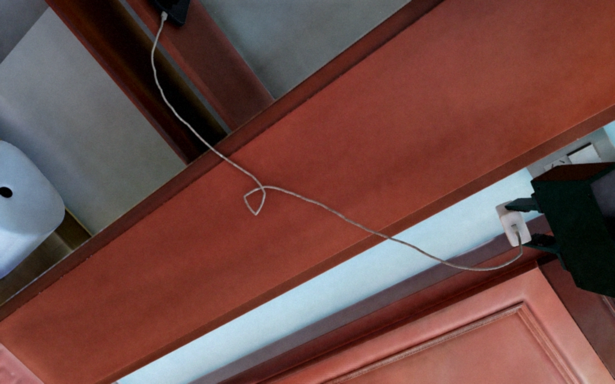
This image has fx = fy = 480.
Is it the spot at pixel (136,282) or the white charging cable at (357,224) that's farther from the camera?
I'd go with the spot at pixel (136,282).
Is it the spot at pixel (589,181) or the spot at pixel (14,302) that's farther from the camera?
I'd go with the spot at pixel (14,302).
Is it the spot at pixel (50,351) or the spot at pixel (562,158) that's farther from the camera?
I'd go with the spot at pixel (50,351).
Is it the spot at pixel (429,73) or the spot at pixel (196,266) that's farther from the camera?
I'd go with the spot at pixel (196,266).
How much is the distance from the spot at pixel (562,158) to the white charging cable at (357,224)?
roughly 13.1 inches
